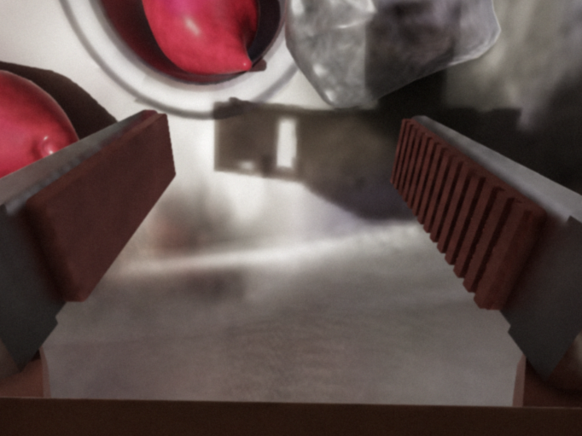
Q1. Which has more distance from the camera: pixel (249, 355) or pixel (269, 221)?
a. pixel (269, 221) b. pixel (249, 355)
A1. a

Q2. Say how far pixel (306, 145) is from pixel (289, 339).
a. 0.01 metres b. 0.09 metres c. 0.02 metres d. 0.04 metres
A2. b

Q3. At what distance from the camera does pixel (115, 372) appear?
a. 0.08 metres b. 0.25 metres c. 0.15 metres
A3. c

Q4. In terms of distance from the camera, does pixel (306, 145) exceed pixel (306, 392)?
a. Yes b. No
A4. a

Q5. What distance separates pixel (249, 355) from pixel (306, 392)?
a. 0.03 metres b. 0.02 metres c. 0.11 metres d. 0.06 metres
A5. a

